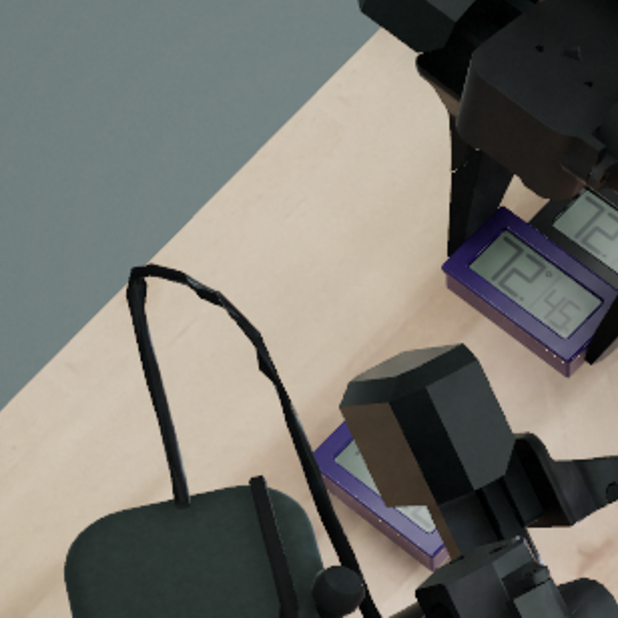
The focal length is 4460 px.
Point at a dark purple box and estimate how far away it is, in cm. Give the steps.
Location: (510, 267)
Edge pixels: (501, 329), (562, 248)
Size in the image = √((562 − 501)² + (329 − 248)²) = 101 px
Real size ≈ 3.5 cm
Distance = focal length × real size ÷ size in the image = 4460 × 3.5 ÷ 101 = 154.6 cm
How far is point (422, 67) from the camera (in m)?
1.48
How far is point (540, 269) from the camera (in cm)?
151.4
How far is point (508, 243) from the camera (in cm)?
152.0
